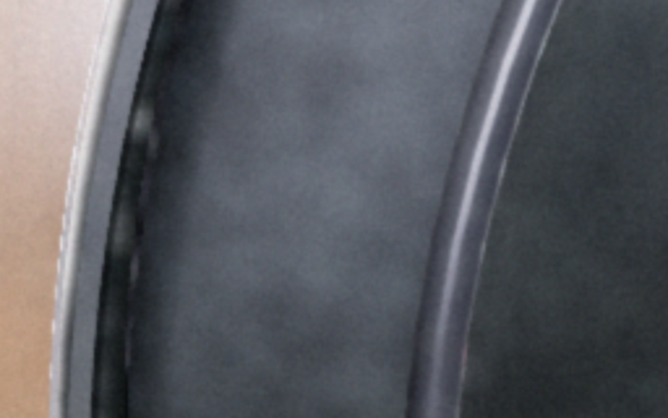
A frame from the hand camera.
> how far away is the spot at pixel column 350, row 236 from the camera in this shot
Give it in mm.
Around 78 mm.
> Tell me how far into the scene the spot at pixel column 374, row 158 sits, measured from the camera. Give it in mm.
Around 77 mm.
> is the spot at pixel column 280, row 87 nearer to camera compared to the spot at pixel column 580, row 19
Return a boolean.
True
